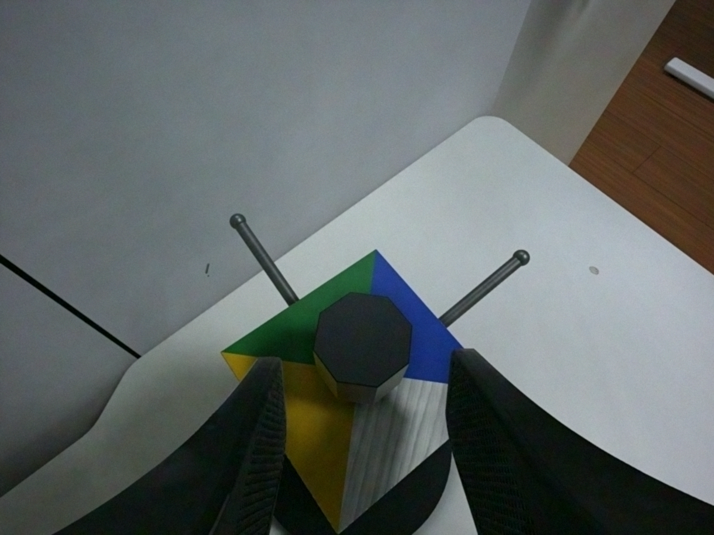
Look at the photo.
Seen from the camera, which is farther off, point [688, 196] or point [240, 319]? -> point [688, 196]
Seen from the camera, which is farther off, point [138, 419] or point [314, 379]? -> point [138, 419]
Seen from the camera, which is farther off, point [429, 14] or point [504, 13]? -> point [504, 13]
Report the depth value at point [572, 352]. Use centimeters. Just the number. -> 35.0
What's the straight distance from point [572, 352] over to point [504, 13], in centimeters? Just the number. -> 26.6
